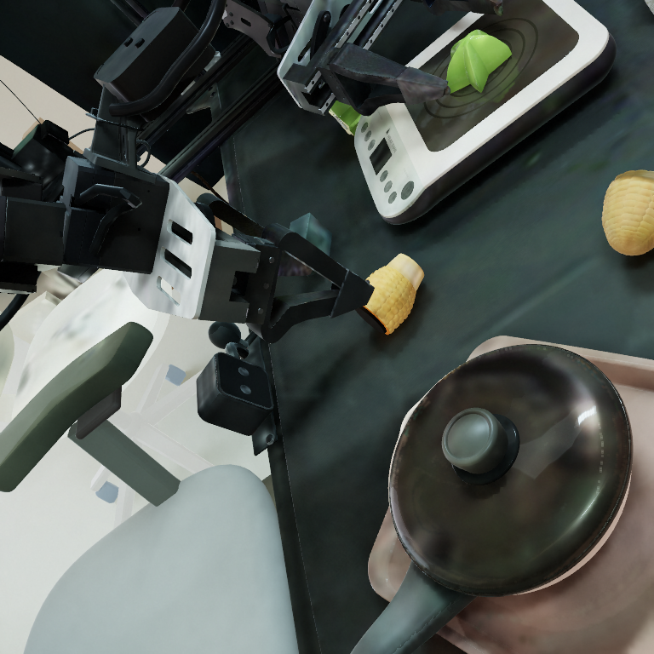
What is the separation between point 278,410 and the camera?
0.500 m

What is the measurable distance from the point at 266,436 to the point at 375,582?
159mm

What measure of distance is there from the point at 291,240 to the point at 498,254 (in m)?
0.154

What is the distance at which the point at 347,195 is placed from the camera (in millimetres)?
592

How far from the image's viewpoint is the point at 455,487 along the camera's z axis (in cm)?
31.2

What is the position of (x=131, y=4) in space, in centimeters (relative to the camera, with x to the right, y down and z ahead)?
(-23.7, -39.0, 87.7)

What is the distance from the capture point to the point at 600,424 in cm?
28.6

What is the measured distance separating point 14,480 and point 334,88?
0.717 metres

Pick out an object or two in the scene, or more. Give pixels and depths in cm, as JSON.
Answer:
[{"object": "green star shaped toy", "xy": [473, 54], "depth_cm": 47.9}, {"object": "cookware", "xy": [527, 445], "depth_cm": 29.9}]

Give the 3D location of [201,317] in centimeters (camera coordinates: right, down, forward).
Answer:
(-5.6, -0.4, 32.2)

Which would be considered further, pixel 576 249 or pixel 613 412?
pixel 576 249

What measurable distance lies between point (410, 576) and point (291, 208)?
1.282 ft

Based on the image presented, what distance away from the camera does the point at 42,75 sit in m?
1.004

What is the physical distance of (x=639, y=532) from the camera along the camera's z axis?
0.978 ft

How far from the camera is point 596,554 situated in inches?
11.99

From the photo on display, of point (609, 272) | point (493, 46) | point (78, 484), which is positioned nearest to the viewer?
point (609, 272)

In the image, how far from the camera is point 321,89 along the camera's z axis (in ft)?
1.757

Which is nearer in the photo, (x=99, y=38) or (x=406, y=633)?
(x=406, y=633)
